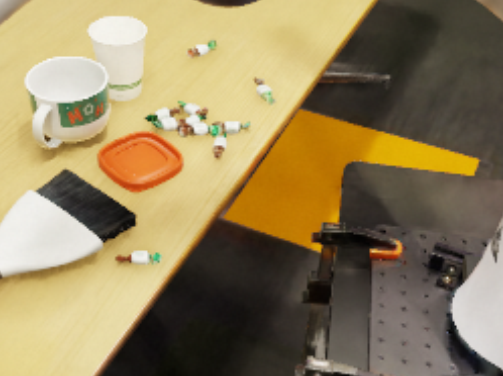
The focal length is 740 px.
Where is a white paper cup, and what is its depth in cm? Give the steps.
Location: (120, 59)
Edge pixels: (118, 16), (118, 100)
Size in the image = 100 − 16 = 84 px
Actual size ≈ 13.1 cm
Depth = focal length × actual size / size in the image = 740 × 13.1 / 84 = 115.4 cm
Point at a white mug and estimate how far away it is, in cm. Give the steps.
Location: (55, 91)
Edge pixels: (30, 106), (108, 94)
Size in the image = √((108 − 30)² + (106 − 94)²) = 79 px
Actual size ≈ 11.4 cm
Depth = focal length × actual size / size in the image = 740 × 11.4 / 79 = 106.8 cm
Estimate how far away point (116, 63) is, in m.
1.15
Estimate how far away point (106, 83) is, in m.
1.08
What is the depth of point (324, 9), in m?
1.44
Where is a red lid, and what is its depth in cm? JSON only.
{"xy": [154, 158], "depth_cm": 110.2}
